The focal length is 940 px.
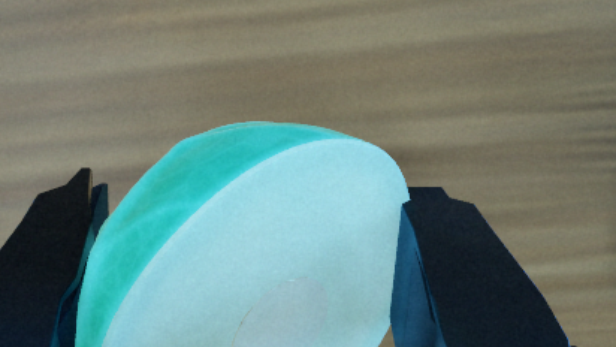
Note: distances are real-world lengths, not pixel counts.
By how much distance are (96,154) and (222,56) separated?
4.7 cm

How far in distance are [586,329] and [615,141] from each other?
0.222ft

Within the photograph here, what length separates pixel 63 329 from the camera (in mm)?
116

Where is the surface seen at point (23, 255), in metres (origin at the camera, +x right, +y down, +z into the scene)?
(-0.039, 0.011, 0.125)

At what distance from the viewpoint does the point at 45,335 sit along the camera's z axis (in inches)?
4.37

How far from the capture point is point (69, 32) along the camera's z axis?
0.227m

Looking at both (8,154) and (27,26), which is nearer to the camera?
(27,26)

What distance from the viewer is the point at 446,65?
230 mm

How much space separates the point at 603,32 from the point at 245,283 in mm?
134

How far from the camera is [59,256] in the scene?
12.5 centimetres

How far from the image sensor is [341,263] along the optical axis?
139 millimetres

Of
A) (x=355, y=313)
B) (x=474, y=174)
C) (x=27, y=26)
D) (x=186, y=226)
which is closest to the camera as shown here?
(x=186, y=226)

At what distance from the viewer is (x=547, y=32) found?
0.736 feet

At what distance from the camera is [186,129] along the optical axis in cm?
24.3

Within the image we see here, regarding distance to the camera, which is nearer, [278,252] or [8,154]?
[278,252]

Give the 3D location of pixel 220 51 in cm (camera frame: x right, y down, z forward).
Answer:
(-2.2, -3.0, 22.9)

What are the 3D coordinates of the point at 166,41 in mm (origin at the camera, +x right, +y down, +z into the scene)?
(-35, -32, 228)

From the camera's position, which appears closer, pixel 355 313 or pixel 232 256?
pixel 232 256

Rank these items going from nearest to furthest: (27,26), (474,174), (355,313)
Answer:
(355,313) < (27,26) < (474,174)

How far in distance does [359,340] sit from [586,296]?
0.142 m

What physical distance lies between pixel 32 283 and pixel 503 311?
0.198 ft

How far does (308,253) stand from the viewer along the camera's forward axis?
5.22 inches
